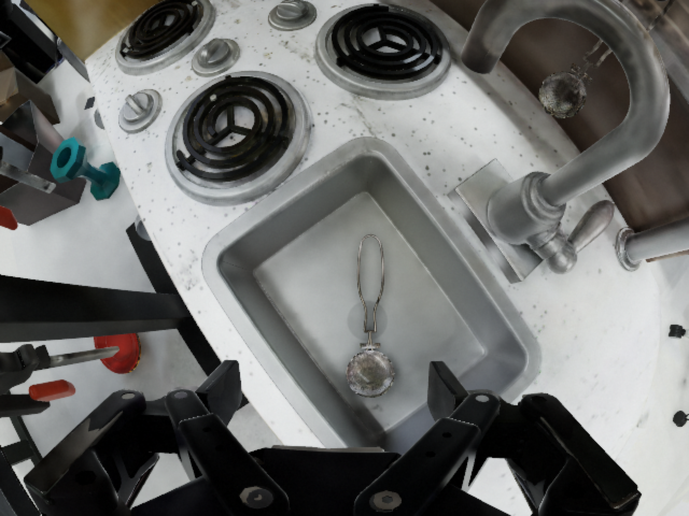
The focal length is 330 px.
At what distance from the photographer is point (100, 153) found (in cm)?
87.9

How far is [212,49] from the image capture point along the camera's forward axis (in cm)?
26.0

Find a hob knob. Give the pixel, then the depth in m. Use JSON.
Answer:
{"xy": [135, 112], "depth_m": 0.252}

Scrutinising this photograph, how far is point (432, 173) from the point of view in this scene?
0.840 feet

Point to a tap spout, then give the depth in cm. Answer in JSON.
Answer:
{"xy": [621, 142], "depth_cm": 10.2}

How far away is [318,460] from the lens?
0.070 meters

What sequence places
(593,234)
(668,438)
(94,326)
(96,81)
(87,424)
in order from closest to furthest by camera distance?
(87,424) < (593,234) < (96,81) < (94,326) < (668,438)

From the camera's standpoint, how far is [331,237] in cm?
31.6

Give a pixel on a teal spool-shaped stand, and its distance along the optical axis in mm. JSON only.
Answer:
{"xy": [61, 161], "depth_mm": 673}

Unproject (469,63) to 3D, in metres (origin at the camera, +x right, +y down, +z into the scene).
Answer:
(0.063, -0.098, 0.137)

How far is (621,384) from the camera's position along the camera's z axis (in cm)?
22.6

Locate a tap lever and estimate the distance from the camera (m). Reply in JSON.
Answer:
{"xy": [589, 224], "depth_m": 0.193}

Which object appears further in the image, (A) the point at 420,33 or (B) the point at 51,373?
(B) the point at 51,373

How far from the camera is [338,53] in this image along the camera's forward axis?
25.7 cm

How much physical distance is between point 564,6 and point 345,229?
26.3 cm

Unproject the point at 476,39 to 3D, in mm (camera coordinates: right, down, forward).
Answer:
(62, -103, 121)

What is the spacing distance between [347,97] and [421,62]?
82 millimetres

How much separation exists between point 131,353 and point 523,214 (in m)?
0.964

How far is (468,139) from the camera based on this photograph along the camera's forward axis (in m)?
0.261

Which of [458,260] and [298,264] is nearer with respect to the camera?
[458,260]

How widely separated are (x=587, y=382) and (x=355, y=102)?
13.04 inches
